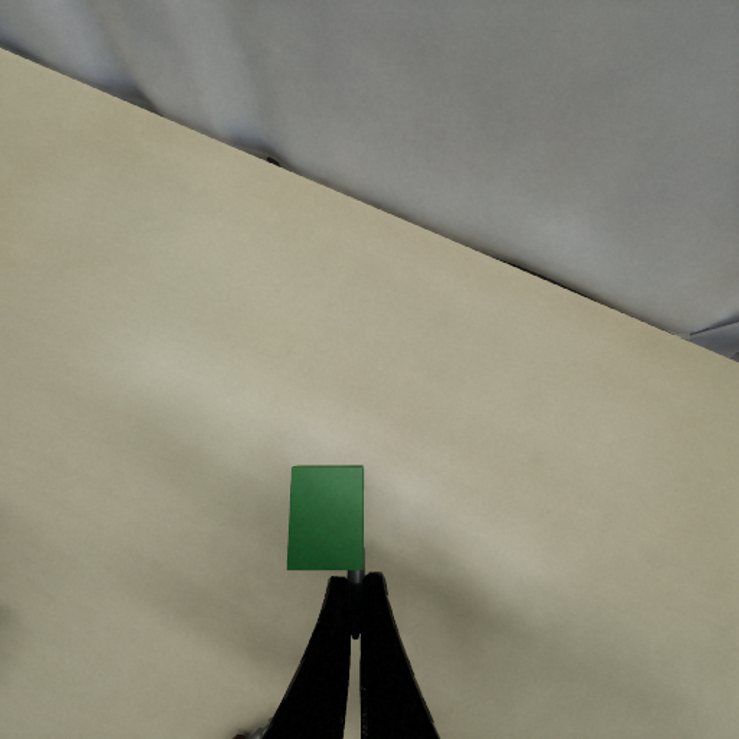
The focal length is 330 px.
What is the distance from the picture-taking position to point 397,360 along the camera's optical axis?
0.227 meters

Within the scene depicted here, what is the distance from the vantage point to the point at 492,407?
224mm

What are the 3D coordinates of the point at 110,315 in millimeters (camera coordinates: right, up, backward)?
(-173, 36, -221)

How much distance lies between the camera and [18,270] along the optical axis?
223mm

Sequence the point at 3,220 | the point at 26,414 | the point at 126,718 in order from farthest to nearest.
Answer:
the point at 3,220 → the point at 26,414 → the point at 126,718

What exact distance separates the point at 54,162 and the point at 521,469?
1.316 ft

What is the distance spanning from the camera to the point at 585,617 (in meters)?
0.197

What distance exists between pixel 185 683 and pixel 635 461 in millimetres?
300

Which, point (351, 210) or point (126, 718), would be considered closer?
point (126, 718)

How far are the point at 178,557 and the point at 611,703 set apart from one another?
0.853 ft

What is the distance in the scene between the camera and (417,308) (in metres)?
0.238

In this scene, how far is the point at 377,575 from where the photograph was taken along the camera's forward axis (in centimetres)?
9.7

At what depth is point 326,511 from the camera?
99mm

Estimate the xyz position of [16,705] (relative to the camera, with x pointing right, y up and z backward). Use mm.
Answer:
(-180, -171, -168)

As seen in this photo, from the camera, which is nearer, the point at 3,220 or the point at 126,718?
the point at 126,718

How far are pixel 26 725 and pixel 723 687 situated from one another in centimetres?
38.2

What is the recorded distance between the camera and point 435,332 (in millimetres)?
234
